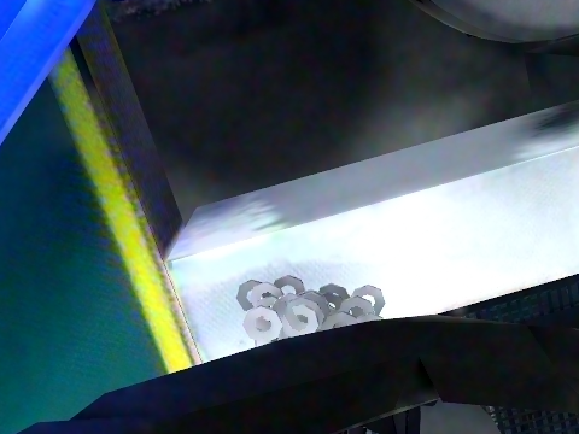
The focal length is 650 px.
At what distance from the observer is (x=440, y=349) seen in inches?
1.48

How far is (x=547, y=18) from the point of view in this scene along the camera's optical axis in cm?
70.8

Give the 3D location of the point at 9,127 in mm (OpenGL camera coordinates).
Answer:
(-70, 23, -173)

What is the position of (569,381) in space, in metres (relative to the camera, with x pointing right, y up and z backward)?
(0.018, -0.011, -0.040)

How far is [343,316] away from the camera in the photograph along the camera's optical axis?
146 mm

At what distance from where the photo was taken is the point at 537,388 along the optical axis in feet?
0.13

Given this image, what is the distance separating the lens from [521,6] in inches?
27.70

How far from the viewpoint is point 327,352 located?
0.04m

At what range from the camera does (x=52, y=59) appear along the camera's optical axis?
167 mm

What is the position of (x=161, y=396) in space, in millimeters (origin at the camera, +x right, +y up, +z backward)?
(-7, -9, -35)

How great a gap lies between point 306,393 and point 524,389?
0.047ft

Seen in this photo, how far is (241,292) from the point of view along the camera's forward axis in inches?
6.36

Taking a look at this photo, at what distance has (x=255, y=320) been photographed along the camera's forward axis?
14.9cm

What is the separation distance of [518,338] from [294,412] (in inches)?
0.59
